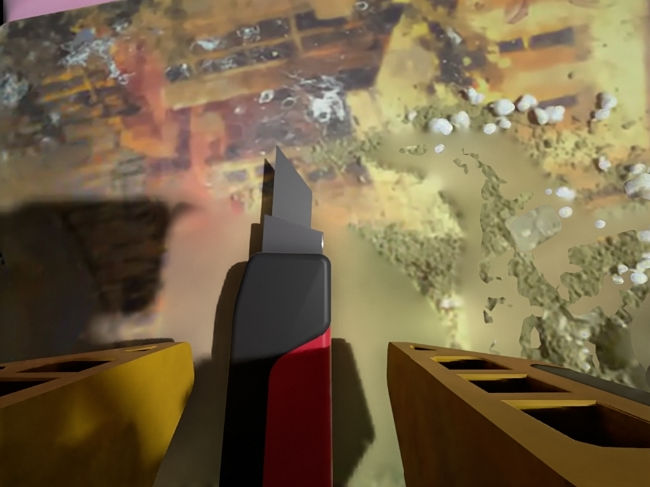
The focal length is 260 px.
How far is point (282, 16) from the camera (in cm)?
11.5
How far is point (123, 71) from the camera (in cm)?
11.2
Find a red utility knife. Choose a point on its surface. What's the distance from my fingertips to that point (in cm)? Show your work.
Where the fingertips would meet: at (290, 356), depth ≈ 7.6 cm
Red utility knife: at (294, 434), depth ≈ 7.4 cm
Forward = object depth - fingertip depth = 7.4 - 7.6 = -0.2 cm
Right of the fingertips ≈ 0.1 cm
Down from the fingertips ≈ 2.2 cm
Total distance = √(forward² + right² + down²) = √((-0.2)² + 0.1² + 2.2²) = 2.2 cm
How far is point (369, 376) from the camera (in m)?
0.09
